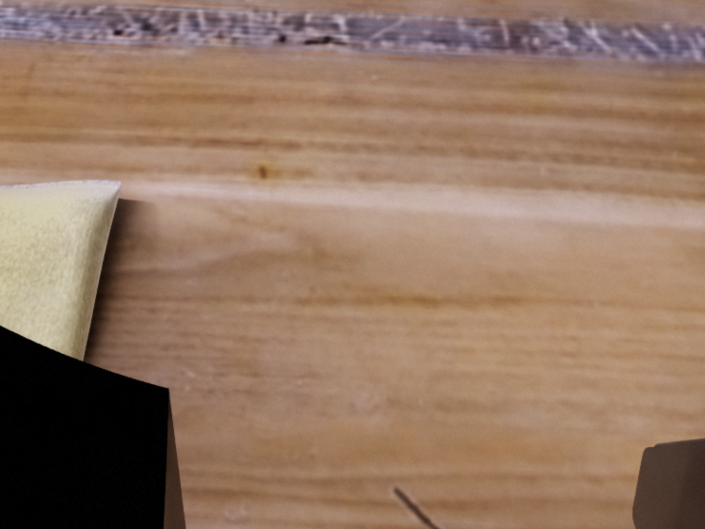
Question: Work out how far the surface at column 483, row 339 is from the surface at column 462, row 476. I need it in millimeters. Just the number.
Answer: 49

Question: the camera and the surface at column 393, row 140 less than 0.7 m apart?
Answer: Yes.

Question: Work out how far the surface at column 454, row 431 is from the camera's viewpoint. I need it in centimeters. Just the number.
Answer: 31.6

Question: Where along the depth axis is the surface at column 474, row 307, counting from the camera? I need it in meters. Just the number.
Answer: 0.338

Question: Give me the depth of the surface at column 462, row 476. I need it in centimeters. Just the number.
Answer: 30.9

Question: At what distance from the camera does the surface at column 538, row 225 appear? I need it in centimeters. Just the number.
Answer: 35.4

